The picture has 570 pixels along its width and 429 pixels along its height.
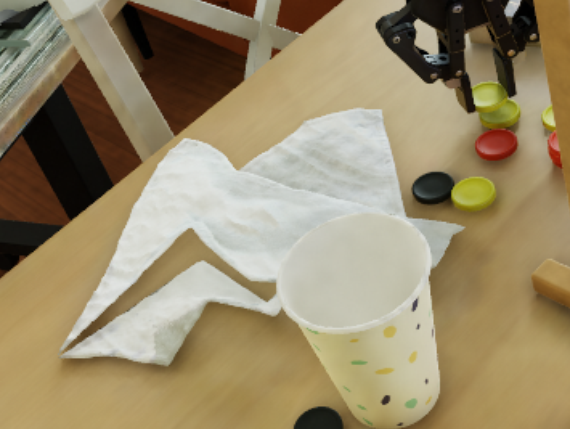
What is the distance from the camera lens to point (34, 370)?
2.569 feet

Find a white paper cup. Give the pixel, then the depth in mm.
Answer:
(362, 330), 571 mm

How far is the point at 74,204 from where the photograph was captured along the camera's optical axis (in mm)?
1783

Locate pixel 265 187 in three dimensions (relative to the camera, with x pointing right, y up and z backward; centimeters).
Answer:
(-1.5, 2.1, -81.7)

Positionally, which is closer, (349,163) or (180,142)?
(349,163)

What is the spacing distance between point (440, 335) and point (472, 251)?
0.075 metres

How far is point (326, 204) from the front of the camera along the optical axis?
789mm

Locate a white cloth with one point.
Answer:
(341,177)

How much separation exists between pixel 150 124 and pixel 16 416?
365mm

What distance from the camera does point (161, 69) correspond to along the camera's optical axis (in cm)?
245.7

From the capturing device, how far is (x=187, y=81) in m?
2.390

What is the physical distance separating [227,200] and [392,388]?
24.7 cm

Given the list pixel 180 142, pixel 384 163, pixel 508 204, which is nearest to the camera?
pixel 508 204

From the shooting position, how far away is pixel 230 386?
2.355 ft

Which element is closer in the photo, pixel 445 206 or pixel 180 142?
pixel 445 206

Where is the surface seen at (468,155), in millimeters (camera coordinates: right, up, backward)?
(140, 46, -816)

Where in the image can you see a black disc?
[315,428]

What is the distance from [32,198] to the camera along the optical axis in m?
2.235

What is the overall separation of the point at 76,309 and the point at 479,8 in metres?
0.378

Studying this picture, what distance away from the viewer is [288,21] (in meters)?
1.796
